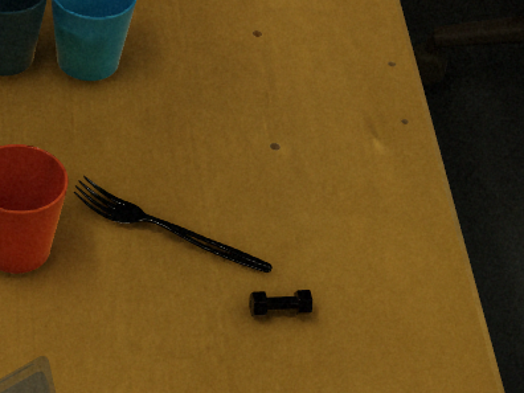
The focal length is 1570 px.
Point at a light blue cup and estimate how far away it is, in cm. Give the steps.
Location: (84, 11)
Edge pixels: (54, 25), (129, 25)
Size in pixels = 129 - 54 = 75 px
Physical size ≈ 6.7 cm
Depth = focal length · physical size / size in pixels = 1570 · 6.7 / 75 = 140.3 cm
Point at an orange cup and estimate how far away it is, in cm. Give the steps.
Location: (0, 191)
Edge pixels: (12, 144), (33, 269)
Size in pixels = √((33 - 12)² + (269 - 144)²) = 127 px
Physical size ≈ 10.3 cm
Depth = focal length · physical size / size in pixels = 1570 · 10.3 / 127 = 127.3 cm
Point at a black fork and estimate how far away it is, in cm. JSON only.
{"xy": [126, 209], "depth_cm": 133.9}
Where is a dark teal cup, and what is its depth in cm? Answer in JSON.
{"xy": [1, 25], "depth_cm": 138.6}
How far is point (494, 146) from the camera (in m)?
2.582
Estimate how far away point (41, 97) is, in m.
1.433
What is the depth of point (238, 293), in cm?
129.4
